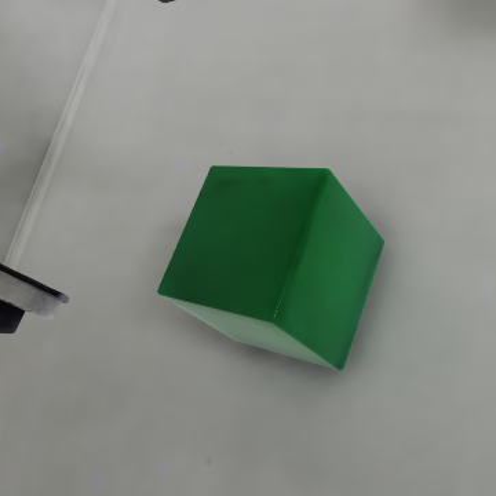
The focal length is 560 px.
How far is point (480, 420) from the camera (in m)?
0.163
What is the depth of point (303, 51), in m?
0.279
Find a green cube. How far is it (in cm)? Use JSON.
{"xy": [263, 234], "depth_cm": 17.2}
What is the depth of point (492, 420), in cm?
16.1
